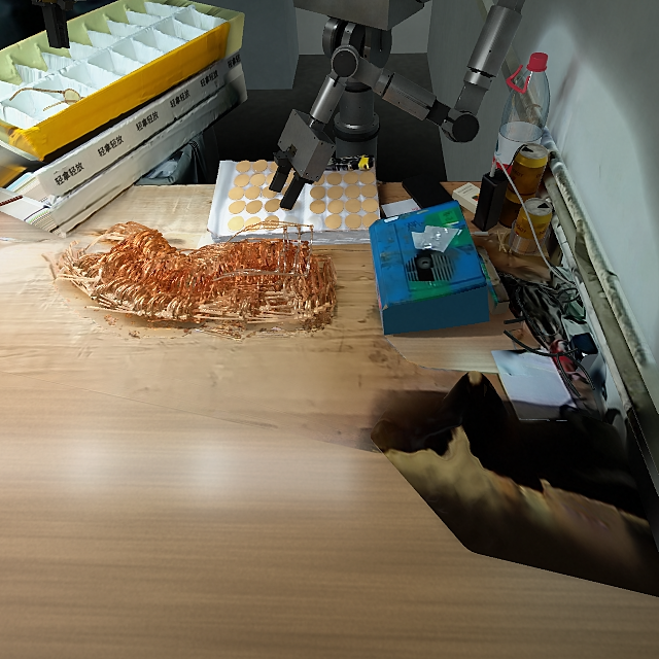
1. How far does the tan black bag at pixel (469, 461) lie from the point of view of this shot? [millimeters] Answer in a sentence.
Its depth is about 783 mm.
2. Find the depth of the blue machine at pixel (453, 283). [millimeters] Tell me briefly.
885 mm.
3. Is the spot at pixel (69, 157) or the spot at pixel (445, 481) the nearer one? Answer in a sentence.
It looks like the spot at pixel (445, 481) is nearer.
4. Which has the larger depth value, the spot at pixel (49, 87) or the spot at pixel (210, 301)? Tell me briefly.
Probably the spot at pixel (49, 87).
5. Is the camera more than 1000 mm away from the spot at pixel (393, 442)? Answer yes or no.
No
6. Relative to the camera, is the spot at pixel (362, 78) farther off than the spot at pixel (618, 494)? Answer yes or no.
Yes
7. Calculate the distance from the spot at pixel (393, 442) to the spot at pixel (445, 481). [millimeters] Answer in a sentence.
The distance is about 101 mm.
